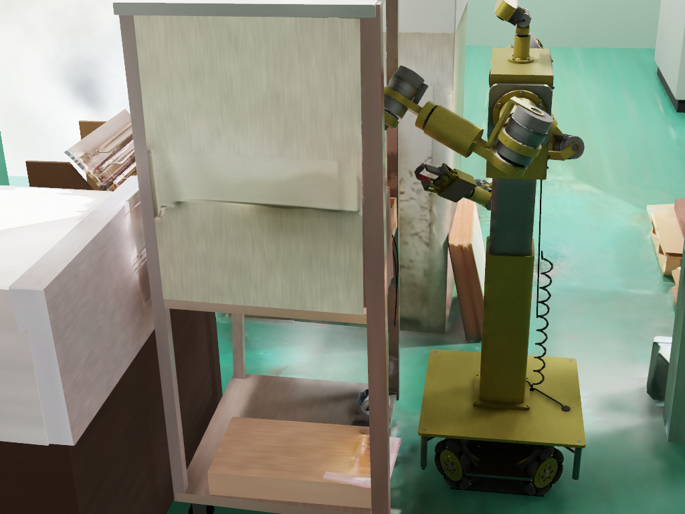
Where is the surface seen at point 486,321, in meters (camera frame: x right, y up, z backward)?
(0.439, -0.196, -2.965)

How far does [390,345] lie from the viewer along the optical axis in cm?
334.8

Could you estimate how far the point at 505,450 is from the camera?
10.164 feet

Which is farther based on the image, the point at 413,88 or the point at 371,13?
the point at 413,88

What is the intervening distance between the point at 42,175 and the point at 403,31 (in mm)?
1425

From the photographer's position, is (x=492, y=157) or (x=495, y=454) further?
(x=495, y=454)

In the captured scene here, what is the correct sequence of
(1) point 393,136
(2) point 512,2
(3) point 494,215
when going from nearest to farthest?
(2) point 512,2, (3) point 494,215, (1) point 393,136

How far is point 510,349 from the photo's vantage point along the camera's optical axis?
2993mm

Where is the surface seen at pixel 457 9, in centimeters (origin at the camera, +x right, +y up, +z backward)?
(41.9, 90.3, -356.1)

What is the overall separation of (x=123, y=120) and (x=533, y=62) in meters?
1.331

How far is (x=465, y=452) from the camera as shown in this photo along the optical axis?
3066 mm

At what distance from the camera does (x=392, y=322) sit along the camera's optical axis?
10.852ft

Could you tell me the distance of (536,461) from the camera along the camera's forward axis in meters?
3.021

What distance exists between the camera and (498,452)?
3.089m

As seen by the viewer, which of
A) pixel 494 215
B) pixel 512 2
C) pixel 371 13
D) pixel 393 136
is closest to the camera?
pixel 371 13

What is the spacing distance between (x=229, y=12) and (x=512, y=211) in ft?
3.372

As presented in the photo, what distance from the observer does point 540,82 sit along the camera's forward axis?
255.1cm

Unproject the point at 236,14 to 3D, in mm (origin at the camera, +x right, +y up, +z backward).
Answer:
(-246, 563, -2261)

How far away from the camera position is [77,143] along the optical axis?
9.474ft

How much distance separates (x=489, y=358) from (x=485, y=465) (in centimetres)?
33.4

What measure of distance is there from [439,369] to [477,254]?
0.830 m

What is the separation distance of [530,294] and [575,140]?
1.861 ft

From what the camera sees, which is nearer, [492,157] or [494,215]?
[492,157]
